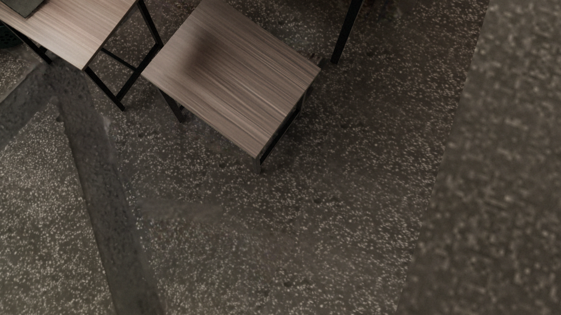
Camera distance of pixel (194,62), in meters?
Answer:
About 1.29 m.
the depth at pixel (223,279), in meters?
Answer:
About 1.59 m.
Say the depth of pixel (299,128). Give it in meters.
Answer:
About 1.71 m.
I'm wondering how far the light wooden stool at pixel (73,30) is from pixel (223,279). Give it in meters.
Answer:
About 0.92 m.
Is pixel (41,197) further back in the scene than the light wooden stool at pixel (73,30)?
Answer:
Yes.
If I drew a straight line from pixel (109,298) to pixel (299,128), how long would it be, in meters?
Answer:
About 0.89 m.
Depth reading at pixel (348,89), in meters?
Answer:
About 1.75 m.
